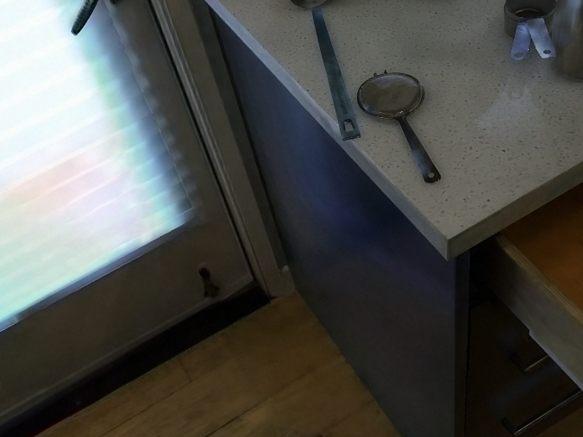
Camera-wise, the small metal measuring cup at (517, 6) or the point at (571, 318), which is closer?
A. the small metal measuring cup at (517, 6)
B. the point at (571, 318)
B. the point at (571, 318)
ok so the point at (532, 94) and the point at (322, 277), which one is further away from the camera in this shot
A. the point at (532, 94)
B. the point at (322, 277)
B. the point at (322, 277)
What distance separates the small metal measuring cup at (517, 6) from the point at (441, 367)?
A. 25.6 cm
B. 47.8 cm
B. 47.8 cm
